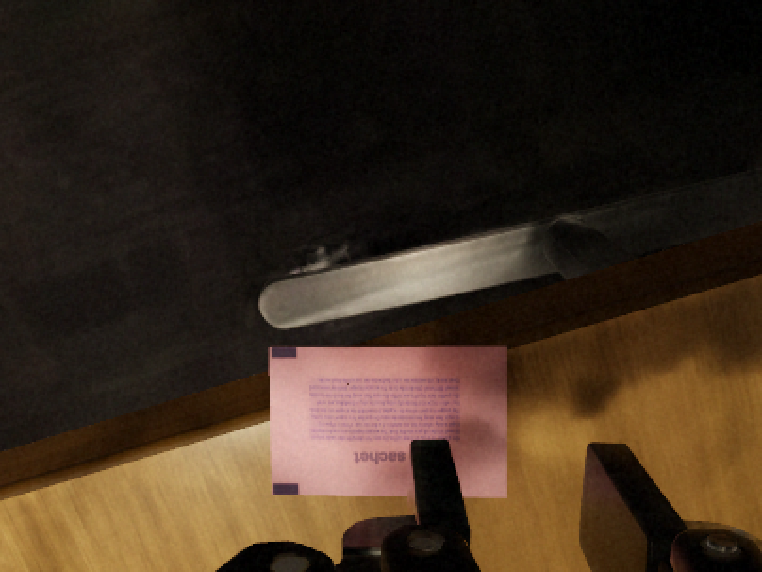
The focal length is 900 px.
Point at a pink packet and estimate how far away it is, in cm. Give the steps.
Pixel: (381, 397)
Edge pixels: (269, 422), (506, 422)
Size in pixels = 506 - 269 = 237 px
Physical size ≈ 5.3 cm
Distance from the camera = focal length * physical size / size in pixels = 900 * 5.3 / 237 = 20.1 cm
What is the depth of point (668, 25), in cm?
90.4
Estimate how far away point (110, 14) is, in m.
0.91
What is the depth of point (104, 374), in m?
1.03
